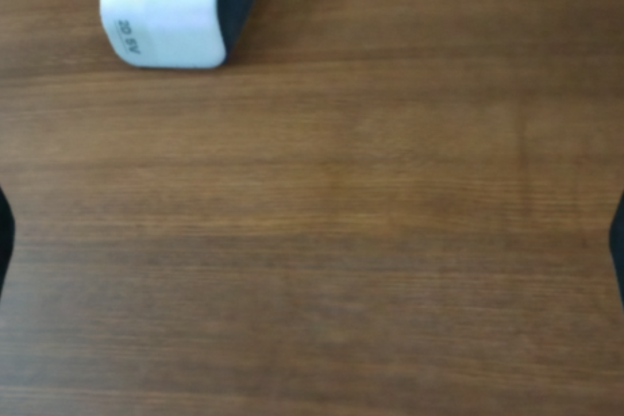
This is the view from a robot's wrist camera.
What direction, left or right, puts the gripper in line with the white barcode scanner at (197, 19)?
left
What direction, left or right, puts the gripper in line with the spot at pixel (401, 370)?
right
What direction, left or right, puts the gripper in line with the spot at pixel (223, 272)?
left
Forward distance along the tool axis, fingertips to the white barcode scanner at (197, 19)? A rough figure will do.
30 centimetres
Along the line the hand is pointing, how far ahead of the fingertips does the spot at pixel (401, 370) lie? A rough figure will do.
7 centimetres
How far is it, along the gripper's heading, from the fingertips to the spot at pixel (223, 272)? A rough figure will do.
13 centimetres
